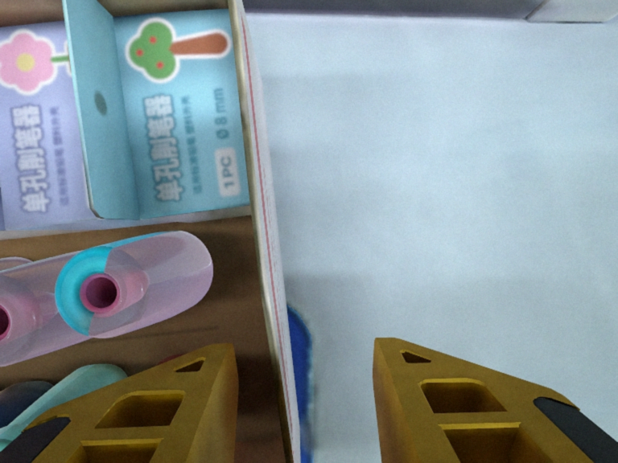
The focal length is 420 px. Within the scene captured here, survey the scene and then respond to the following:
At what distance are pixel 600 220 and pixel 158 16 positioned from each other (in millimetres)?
187

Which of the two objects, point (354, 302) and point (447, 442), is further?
point (354, 302)

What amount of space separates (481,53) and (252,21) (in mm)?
98

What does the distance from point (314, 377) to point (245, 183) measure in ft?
0.329

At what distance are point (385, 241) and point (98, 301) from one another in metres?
0.111

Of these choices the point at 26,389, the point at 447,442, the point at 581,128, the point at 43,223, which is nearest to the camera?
the point at 447,442

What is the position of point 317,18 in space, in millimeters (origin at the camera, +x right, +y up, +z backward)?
(4, 89, -174)

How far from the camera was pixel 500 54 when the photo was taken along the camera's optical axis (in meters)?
0.177

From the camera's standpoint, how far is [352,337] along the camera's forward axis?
17.7 cm

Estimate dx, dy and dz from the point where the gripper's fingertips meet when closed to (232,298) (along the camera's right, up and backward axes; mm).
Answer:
(-30, 0, -77)

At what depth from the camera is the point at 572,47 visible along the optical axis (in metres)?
0.178

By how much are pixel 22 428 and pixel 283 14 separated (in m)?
0.171

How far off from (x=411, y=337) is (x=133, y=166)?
0.128 m

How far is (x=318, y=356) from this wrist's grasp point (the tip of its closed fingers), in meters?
0.088

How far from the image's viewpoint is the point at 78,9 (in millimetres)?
95

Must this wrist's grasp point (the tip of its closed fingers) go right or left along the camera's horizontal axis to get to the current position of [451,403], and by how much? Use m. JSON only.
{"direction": "right", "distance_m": 0.026}

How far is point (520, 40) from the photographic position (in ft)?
0.581

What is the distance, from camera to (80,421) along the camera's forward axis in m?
0.061

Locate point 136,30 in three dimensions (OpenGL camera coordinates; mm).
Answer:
(-47, 54, -113)

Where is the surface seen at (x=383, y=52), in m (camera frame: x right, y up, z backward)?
(0.031, 0.075, -0.175)

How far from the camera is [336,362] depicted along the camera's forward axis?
0.177 meters

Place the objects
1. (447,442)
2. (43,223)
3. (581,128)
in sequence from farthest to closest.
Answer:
(581,128) > (43,223) > (447,442)

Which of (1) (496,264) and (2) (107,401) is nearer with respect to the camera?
(2) (107,401)

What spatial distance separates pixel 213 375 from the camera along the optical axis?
73 mm

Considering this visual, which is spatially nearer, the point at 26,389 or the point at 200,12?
the point at 200,12

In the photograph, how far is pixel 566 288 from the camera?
0.179m

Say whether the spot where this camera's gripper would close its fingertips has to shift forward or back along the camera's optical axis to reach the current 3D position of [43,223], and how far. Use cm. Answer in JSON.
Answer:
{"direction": "forward", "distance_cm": 1.9}
